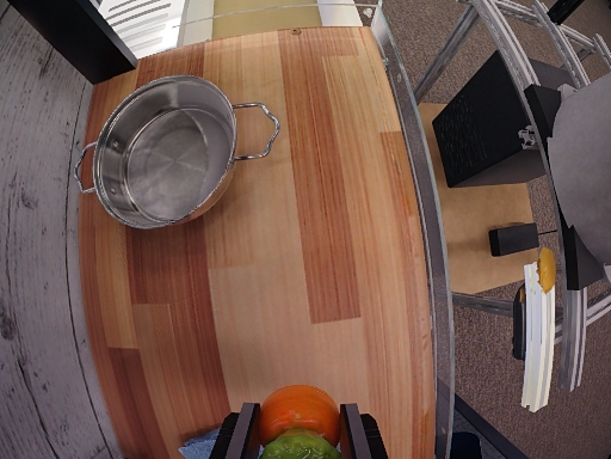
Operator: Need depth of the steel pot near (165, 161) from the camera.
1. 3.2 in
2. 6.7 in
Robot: 2. 6.7 in
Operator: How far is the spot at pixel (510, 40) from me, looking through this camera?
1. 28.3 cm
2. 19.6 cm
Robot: 2. 19.6 cm
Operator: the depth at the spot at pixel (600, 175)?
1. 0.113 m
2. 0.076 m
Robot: 1. 0.113 m
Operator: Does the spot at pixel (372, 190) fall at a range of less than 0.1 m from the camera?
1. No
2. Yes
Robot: 1. No
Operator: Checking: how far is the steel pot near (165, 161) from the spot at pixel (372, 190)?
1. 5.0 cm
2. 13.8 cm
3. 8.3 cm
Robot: 2. 13.8 cm
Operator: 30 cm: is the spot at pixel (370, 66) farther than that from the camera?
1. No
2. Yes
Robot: 1. No
